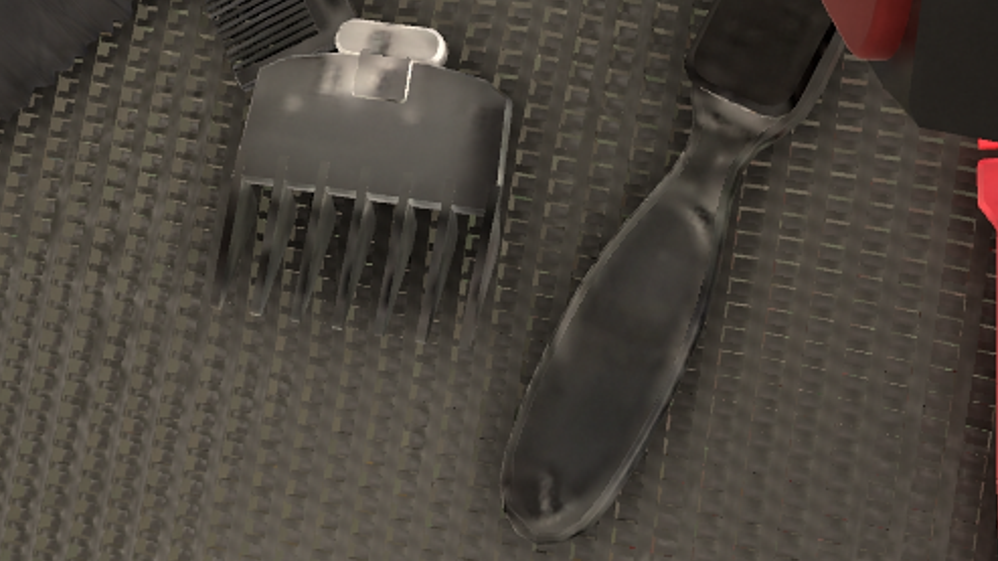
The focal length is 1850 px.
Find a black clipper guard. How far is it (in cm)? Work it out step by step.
Location: (393, 75)
Endpoints: (347, 315), (396, 24)
Span in the image = sqrt((396 - 347)^2 + (315 - 24)^2) = 295 px
Real span ≈ 5.3 cm
Depth = focal length * real span / span in the image = 1850 * 5.3 / 295 = 33.2 cm
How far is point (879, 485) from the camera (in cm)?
30.7
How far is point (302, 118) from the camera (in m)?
0.33
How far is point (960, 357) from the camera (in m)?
0.30
